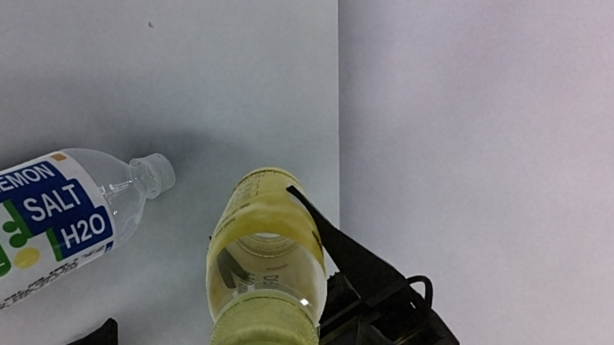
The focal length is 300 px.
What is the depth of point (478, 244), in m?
0.513
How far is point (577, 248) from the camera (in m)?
0.438
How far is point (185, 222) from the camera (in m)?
0.304
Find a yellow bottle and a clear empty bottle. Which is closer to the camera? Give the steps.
Yellow bottle: at (288, 266), depth ≈ 10.0 cm
Clear empty bottle: at (51, 214), depth ≈ 15.3 cm
Compare the depths: 10.0 < 15.3
Closer to the camera: yellow bottle
